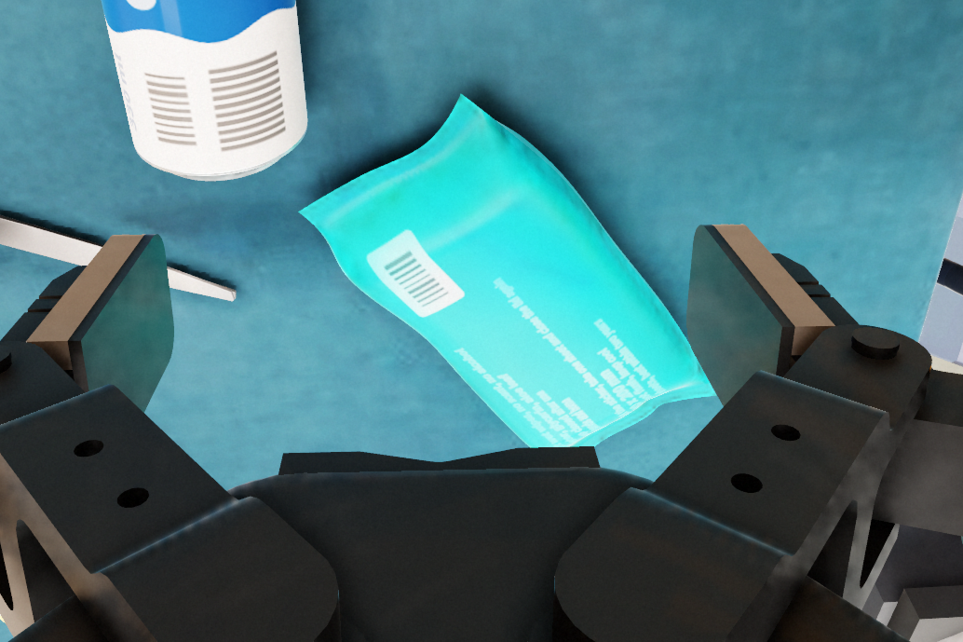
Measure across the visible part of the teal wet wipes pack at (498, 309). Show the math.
Physical size ~ 9.3 cm
Endpoints: (441, 354), (604, 228)
Size in pixels = sqrt((604 - 441)**2 + (354 - 228)**2) = 206 px
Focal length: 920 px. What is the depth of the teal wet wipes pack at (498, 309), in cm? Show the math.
Depth = focal length * physical size / size in pixels = 920 * 9.3 / 206 = 41.5 cm
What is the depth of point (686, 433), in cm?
51.1
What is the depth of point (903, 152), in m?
0.413
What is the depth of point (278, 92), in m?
0.321
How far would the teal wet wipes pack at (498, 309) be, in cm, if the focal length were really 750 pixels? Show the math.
Depth = focal length * physical size / size in pixels = 750 * 9.3 / 206 = 33.9 cm
